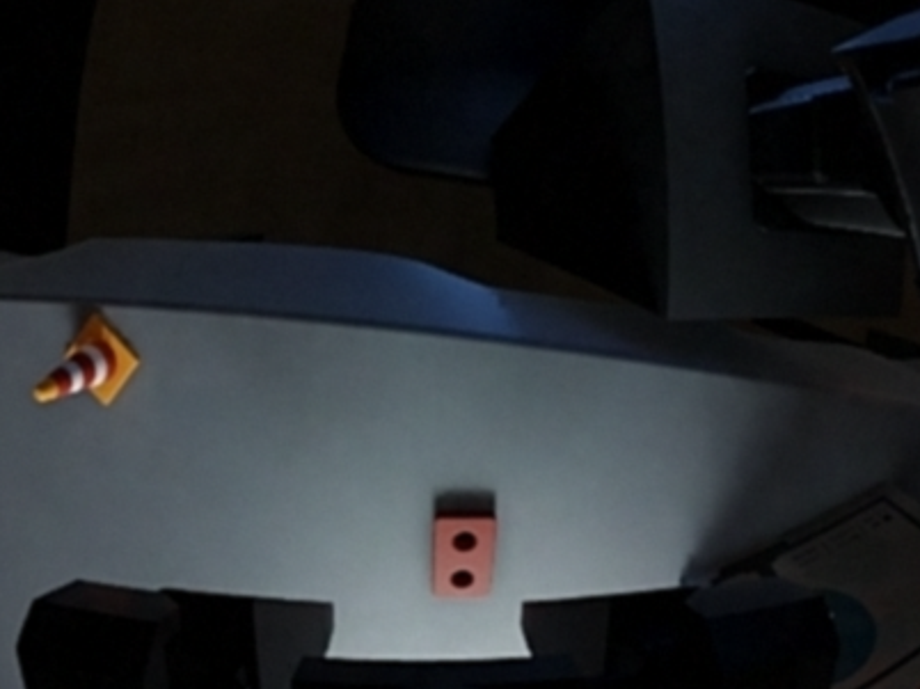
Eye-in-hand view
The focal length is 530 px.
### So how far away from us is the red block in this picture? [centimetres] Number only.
21

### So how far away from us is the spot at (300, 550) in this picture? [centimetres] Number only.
22

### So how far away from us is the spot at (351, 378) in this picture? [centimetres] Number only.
20

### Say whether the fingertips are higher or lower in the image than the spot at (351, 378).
Lower.

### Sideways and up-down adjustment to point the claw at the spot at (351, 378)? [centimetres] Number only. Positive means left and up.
(3, 9)

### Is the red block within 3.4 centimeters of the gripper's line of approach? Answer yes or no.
Yes.

